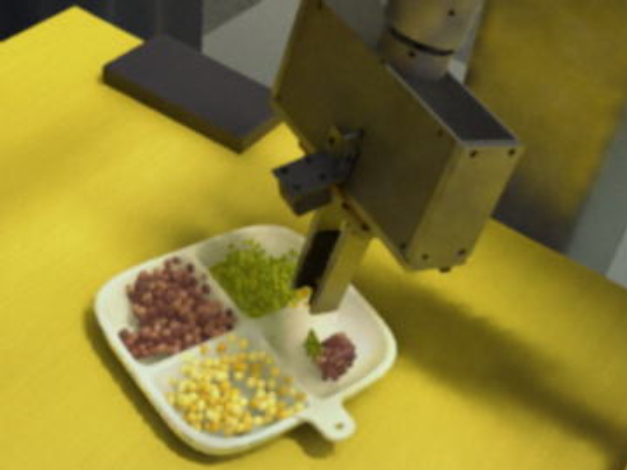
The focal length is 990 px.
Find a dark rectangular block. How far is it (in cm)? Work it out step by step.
Location: (203, 107)
Opposite edges: (124, 53), (271, 130)
Apparent size = √((271 - 124)² + (130 - 53)²) = 166 px
Actual size ≈ 14.8 cm
Distance = focal length × actual size / apparent size = 990 × 14.8 / 166 = 88.3 cm
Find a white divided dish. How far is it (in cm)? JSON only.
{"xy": [322, 402], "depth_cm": 62.7}
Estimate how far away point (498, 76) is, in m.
0.825
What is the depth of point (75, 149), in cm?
78.3
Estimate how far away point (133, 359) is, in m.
0.623
